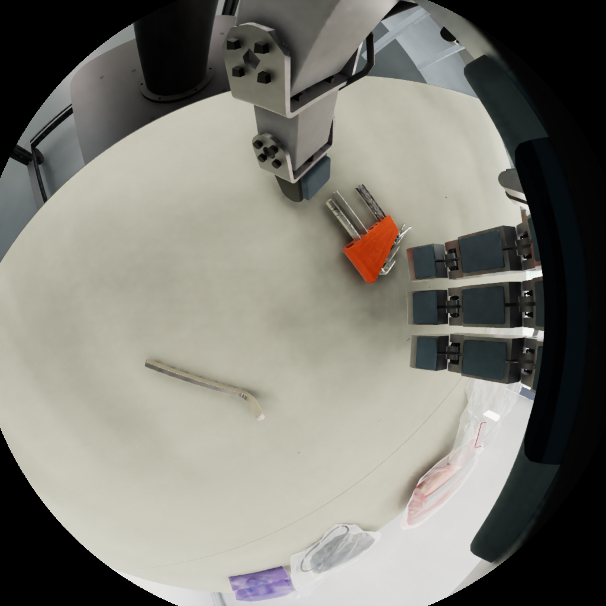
- straight-line distance the clear plastic bag at pixel <334, 556> to the red package at pixel <432, 499> (millimetres): 202
- larger camera distance the orange hex key holder at pixel <379, 243> or the red package at pixel <432, 499>: red package
- the orange hex key holder at pixel <379, 243> to the loose hex key at pixel <172, 372> dist (millimetres): 157
- the clear plastic bag at pixel <334, 556> observed depth (millimetres): 213
- the point at <316, 199> to the point at <334, 481> dist (millimetres): 279
- which nearer the point at <522, 203> or the point at <499, 165>: point at <522, 203>
- camera depth of the loose hex key at pixel <172, 372> (millimetres): 112
